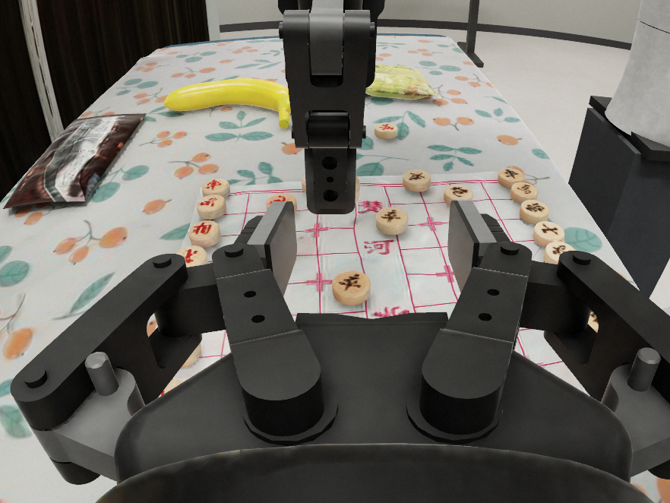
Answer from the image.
Prompt: Which has more distance from the camera: the green snack bag located at 390,82 or the dark brown snack packet located at 57,169?
Response: The green snack bag.

Prompt: Camera-to-yellow banana located at 181,102 range?
Response: 539 mm.

Prompt: What distance separates the wooden chess piece black soldier located at 348,281 from the camera?
Response: 292 mm.

Prompt: What's the depth of the spot at pixel 367,317 in this frame?
Response: 282 mm.

Prompt: Range to the spot at pixel 207,227?
Response: 342 mm.

Prompt: Calculate the distance from the wooden chess piece black soldier located at 348,281 to the green snack bag located at 390,82.
Response: 349 mm.

Prompt: depth of the spot at pixel 352,376
Response: 75 mm.

